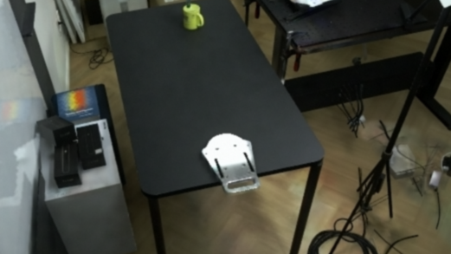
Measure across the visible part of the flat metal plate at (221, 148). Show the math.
Real span ≈ 15.9 cm
Edge pixels: (211, 169), (253, 159)
Span in pixels = sqrt((253 - 211)^2 + (169 - 159)^2) = 43 px
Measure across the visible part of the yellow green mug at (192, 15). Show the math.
Real span ≈ 12.2 cm
Edge pixels: (192, 4), (193, 29)
Span in pixels = sqrt((193 - 192)^2 + (29 - 4)^2) = 25 px
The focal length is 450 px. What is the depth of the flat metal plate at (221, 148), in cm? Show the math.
Distance from the camera = focal length * real span / span in pixels = 450 * 15.9 / 43 = 166.4 cm
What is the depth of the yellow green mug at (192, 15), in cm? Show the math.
Distance from the camera = focal length * real span / span in pixels = 450 * 12.2 / 25 = 219.6 cm
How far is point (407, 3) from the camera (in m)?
2.091
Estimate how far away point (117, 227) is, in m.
2.099
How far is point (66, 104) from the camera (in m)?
2.306
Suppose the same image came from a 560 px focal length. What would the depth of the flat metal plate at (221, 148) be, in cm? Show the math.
Distance from the camera = focal length * real span / span in pixels = 560 * 15.9 / 43 = 207.1 cm
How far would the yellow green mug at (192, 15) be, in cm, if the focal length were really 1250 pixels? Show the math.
Distance from the camera = focal length * real span / span in pixels = 1250 * 12.2 / 25 = 610.0 cm
